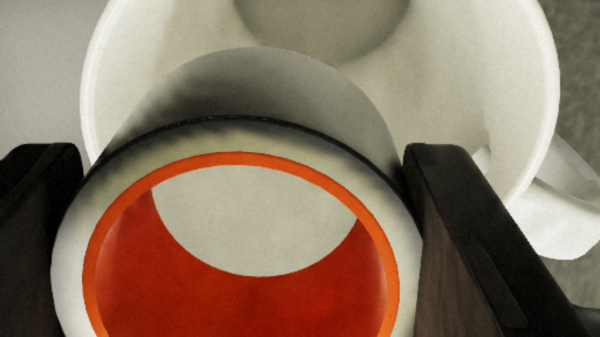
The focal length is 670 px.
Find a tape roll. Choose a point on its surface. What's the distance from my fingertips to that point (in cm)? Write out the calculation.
Where the fingertips would meet: at (251, 220), depth ≈ 7.6 cm
Tape roll: at (96, 282), depth ≈ 6.3 cm
Forward = object depth - fingertip depth = 6.3 - 7.6 = -1.3 cm
Right of the fingertips ≈ -1.3 cm
Down from the fingertips ≈ 0.5 cm
Total distance = sqrt(forward^2 + right^2 + down^2) = sqrt((-1.3)^2 + (-1.3)^2 + 0.5^2) = 1.9 cm
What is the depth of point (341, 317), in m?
0.075
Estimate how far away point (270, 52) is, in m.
0.077
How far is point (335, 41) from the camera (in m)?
0.221
